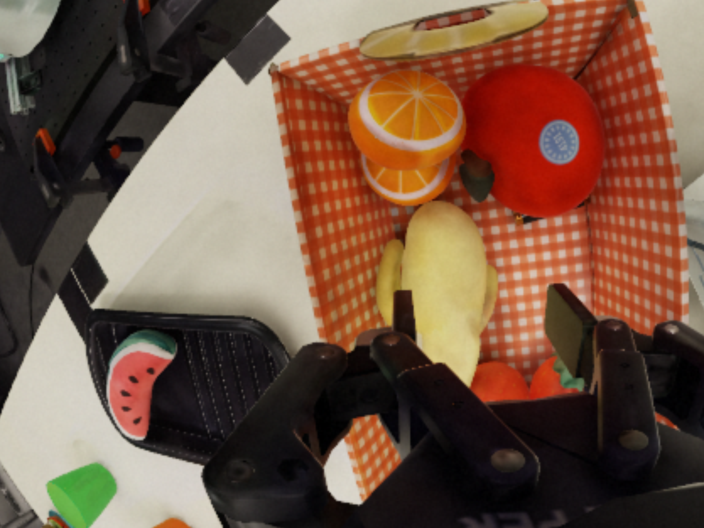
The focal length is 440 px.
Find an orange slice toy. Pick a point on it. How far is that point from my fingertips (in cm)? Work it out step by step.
Where the fingertips would meet: pixel (479, 305), depth ≈ 16.9 cm
Orange slice toy: pixel (414, 123), depth ≈ 19.5 cm
Forward = object depth - fingertip depth = 19.5 - 16.9 = 2.6 cm
Right of the fingertips ≈ -2.4 cm
Down from the fingertips ≈ -7.9 cm
Straight-line distance = √(forward² + right² + down²) = √(2.6² + (-2.4)² + (-7.9)²) = 8.7 cm
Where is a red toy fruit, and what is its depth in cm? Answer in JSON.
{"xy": [527, 142], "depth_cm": 18.9}
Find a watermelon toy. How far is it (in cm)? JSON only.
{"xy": [129, 400], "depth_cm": 32.2}
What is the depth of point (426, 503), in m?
0.067
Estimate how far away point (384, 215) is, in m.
0.278
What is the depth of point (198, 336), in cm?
34.5
